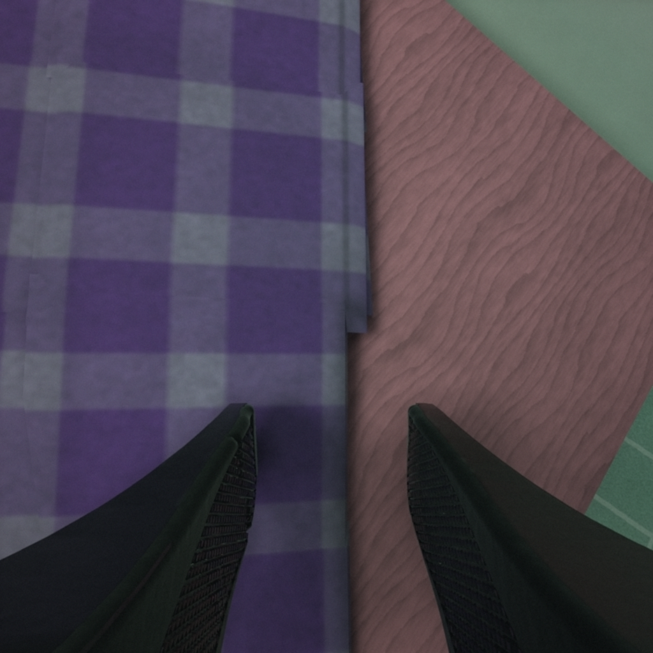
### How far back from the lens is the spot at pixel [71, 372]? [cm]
10.2 centimeters

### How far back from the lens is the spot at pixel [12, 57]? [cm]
11.2 centimeters

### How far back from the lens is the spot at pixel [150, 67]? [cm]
11.6 centimeters

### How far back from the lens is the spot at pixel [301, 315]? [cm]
11.4 centimeters

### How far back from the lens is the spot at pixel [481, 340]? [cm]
13.2 centimeters

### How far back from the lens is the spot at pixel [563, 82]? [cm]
17.8 centimeters

